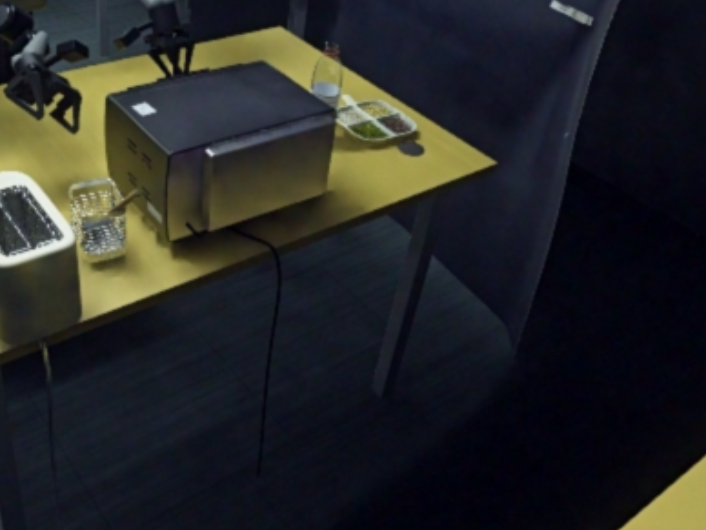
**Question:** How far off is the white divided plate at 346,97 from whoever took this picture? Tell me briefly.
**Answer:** About 1.81 m from the camera.

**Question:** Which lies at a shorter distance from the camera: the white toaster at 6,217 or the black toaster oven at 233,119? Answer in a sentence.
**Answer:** Pretty sure it's the white toaster.

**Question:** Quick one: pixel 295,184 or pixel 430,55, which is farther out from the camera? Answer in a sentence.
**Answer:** Pixel 430,55 is the farther one.

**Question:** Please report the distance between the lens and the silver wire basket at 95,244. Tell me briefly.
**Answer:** 1.24 m or so.

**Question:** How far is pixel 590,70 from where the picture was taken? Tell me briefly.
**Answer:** Depth: 1.83 m.

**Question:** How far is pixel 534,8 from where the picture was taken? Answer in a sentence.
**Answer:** It's roughly 2.05 m from the lens.

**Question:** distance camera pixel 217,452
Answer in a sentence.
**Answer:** Pixel 217,452 sits about 1.93 m away.

